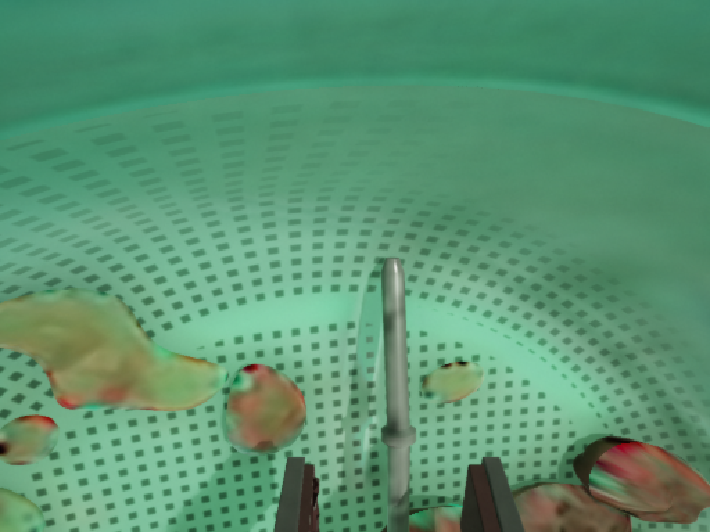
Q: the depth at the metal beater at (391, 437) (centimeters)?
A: 12.2 centimetres
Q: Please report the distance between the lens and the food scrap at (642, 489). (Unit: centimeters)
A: 13.6 centimetres
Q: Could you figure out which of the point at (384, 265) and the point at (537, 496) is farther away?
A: the point at (537, 496)
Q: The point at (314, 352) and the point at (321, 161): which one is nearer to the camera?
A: the point at (321, 161)
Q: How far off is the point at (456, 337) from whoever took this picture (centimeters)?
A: 13.8 centimetres
